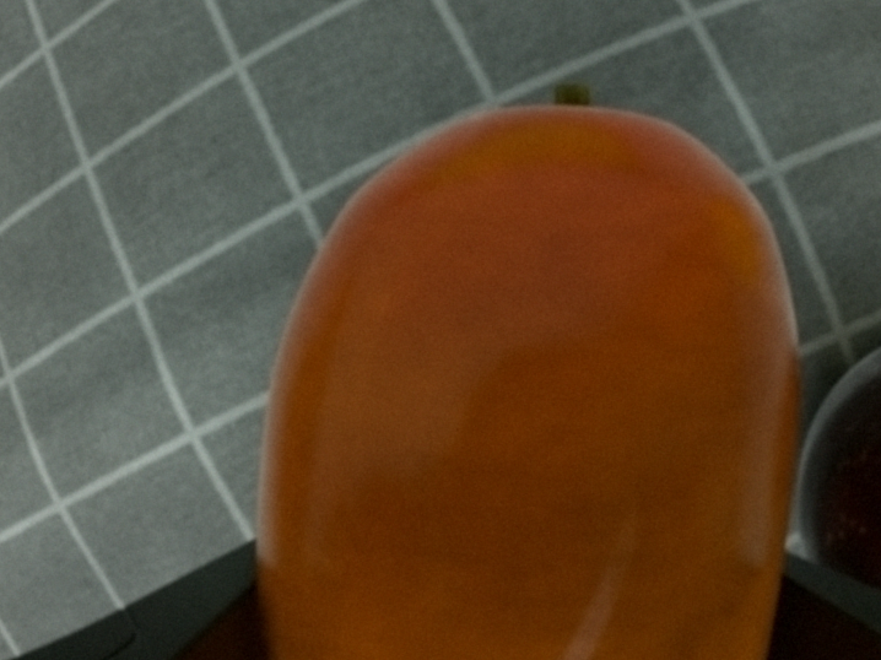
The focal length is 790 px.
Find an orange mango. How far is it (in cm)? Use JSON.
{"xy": [599, 487], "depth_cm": 6.0}
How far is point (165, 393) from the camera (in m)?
0.176
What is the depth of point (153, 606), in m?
0.072
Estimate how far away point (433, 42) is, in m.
0.157
